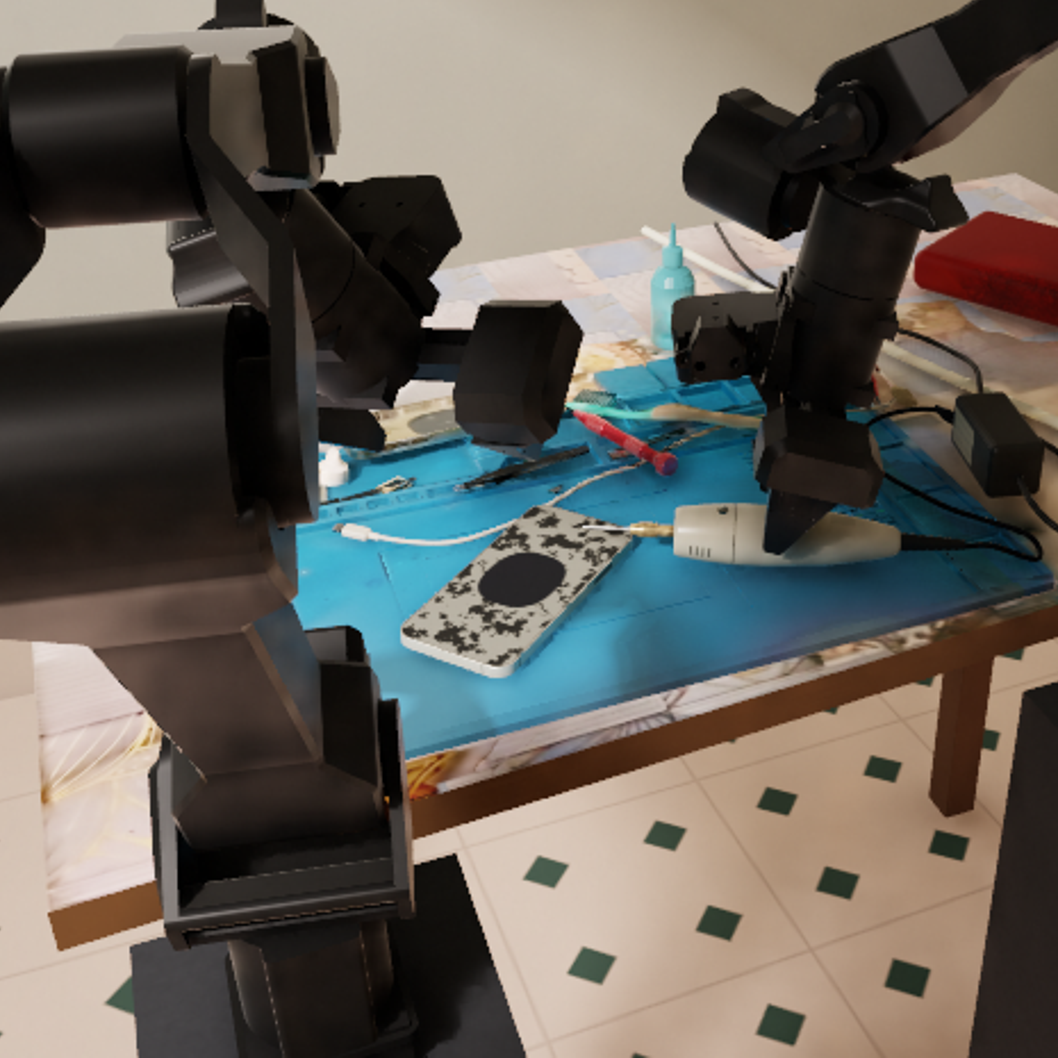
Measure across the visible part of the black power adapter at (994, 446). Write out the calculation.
True size: about 4.7 cm
Endpoints: (967, 465), (1028, 424)
Size in the image = sqrt((1028 - 967)^2 + (465 - 424)^2) = 73 px
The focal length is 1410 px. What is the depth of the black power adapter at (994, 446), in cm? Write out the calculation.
Distance = focal length * true size / size in the image = 1410 * 4.7 / 73 = 90.8 cm
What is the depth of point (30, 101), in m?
0.30
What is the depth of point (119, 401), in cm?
25.8
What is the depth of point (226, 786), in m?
0.46
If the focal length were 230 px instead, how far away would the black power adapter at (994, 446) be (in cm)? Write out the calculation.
Distance = focal length * true size / size in the image = 230 * 4.7 / 73 = 14.8 cm
